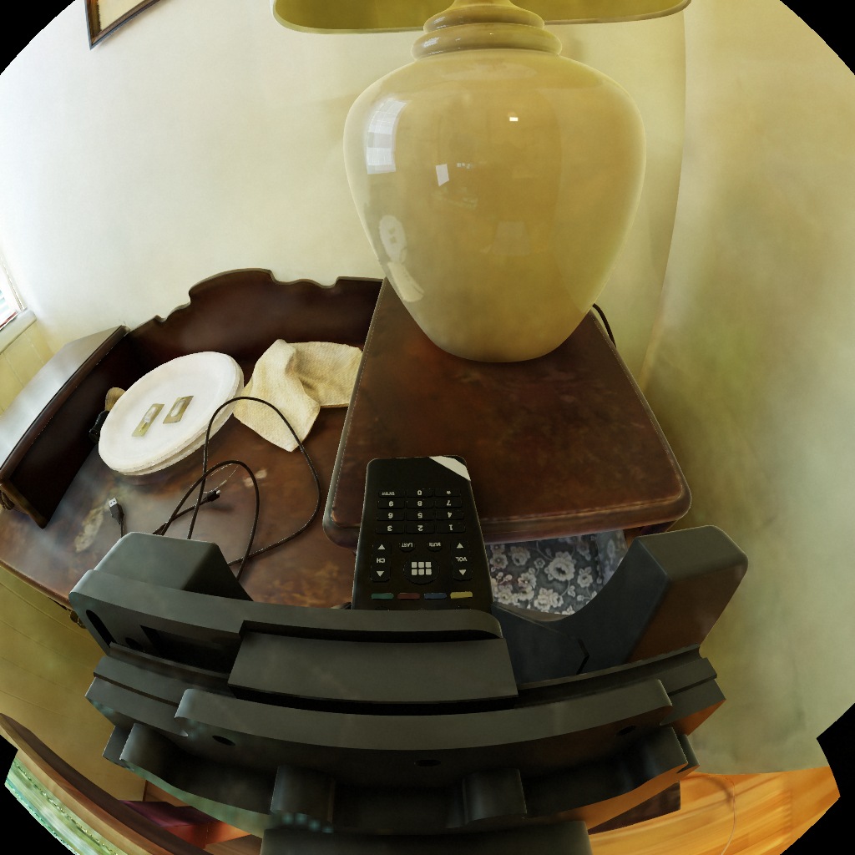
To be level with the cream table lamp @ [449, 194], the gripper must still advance 10.4 cm.
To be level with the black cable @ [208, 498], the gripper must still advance 21.5 cm.
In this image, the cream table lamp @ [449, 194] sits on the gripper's right.
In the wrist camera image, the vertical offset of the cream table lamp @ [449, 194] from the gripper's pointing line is 17.5 cm up.
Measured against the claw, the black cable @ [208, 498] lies left.
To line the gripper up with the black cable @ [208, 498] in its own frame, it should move 23.1 cm left and 8.6 cm down.
